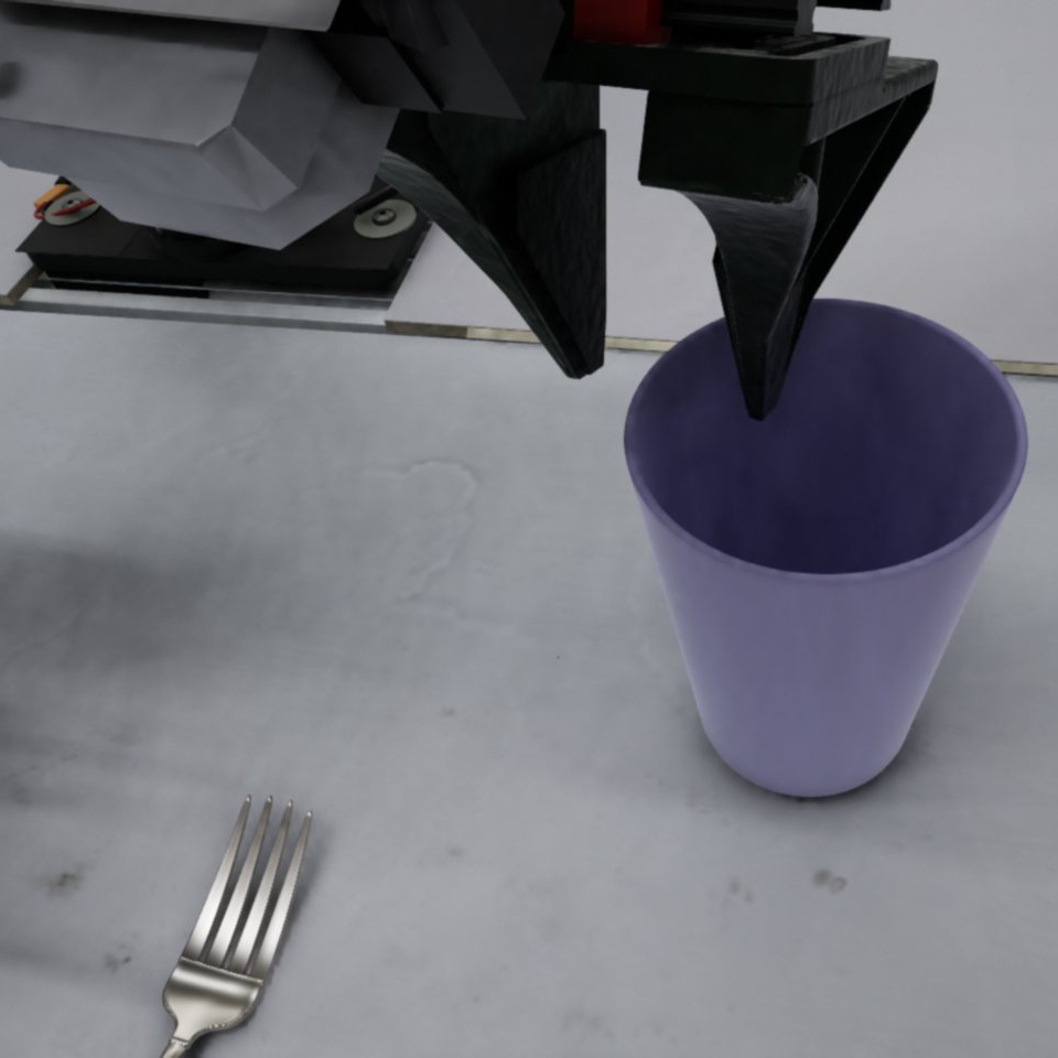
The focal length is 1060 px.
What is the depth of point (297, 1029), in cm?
28.6
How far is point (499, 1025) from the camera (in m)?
0.280
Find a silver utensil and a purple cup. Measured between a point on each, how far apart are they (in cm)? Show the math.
Silver utensil: pixel (223, 1000), depth ≈ 29.1 cm
Purple cup: pixel (899, 504), depth ≈ 28.7 cm
Difference across the image ≈ 22.8 cm
Depth difference = 29.1 − 28.7 = 0.4 cm
Distance = √(difference across the image² + depth difference²) = √(22.8² + 0.4²) = 22.8 cm
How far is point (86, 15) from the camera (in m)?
0.104
